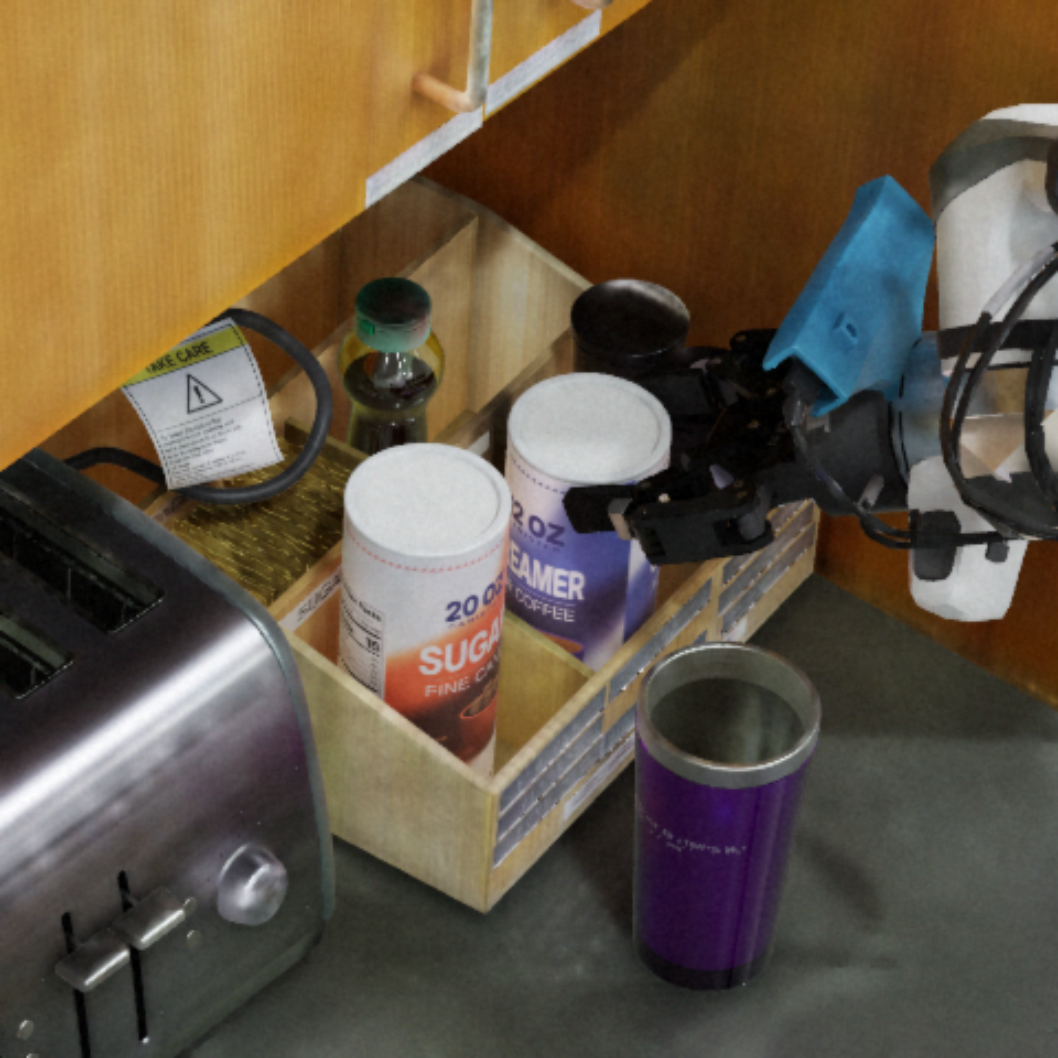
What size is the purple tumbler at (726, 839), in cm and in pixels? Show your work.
Physical size: about 17.0 cm
Edge pixels: (724, 989), (729, 641)
Apparent size = sqrt((729 - 724)^2 + (989 - 641)^2) = 348 px
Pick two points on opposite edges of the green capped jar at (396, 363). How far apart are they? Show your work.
Physical size: about 5.2 cm
Edge pixels: (337, 372), (445, 357)
Apparent size = sqrt((445 - 337)^2 + (372 - 357)^2) = 109 px
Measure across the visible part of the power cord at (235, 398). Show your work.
Physical size: about 9.3 cm
Edge pixels: (168, 489), (288, 330)
Apparent size = sqrt((288 - 168)^2 + (489 - 330)^2) = 199 px
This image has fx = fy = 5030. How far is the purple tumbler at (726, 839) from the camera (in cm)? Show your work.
Distance from the camera = focal length * physical size / apparent size = 5030 * 17.0 / 348 = 245.7 cm
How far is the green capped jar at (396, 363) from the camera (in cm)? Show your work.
Distance from the camera = focal length * physical size / apparent size = 5030 * 5.2 / 109 = 240.0 cm
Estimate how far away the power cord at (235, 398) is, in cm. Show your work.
Distance from the camera = focal length * physical size / apparent size = 5030 * 9.3 / 199 = 235.1 cm
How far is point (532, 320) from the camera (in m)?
2.555
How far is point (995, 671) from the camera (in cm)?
251.5
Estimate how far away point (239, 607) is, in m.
2.212
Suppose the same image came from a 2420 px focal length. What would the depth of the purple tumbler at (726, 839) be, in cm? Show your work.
Distance from the camera = focal length * physical size / apparent size = 2420 * 17.0 / 348 = 118.2 cm
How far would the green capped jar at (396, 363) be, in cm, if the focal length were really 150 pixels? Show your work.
Distance from the camera = focal length * physical size / apparent size = 150 * 5.2 / 109 = 7.2 cm
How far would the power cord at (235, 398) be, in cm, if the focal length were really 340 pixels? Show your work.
Distance from the camera = focal length * physical size / apparent size = 340 * 9.3 / 199 = 15.9 cm
